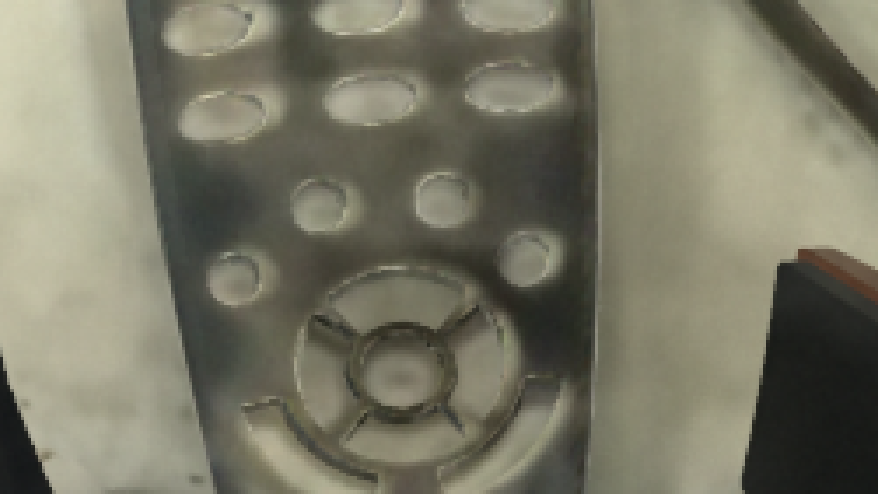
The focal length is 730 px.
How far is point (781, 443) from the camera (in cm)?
6.1
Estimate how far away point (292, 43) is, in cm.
7.6
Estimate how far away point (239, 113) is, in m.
0.077
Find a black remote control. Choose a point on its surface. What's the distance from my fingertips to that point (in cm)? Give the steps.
Where the fingertips would meet: pixel (397, 410), depth ≈ 6.6 cm
Black remote control: pixel (337, 190), depth ≈ 8.2 cm
Ahead = object depth − fingertip depth = 8.2 − 6.6 = 1.6 cm
Right of the fingertips ≈ -0.6 cm
Down from the fingertips ≈ -2.4 cm
Total distance = √(ahead² + right² + down²) = √(1.6² + (-0.6)² + (-2.4)²) = 2.9 cm
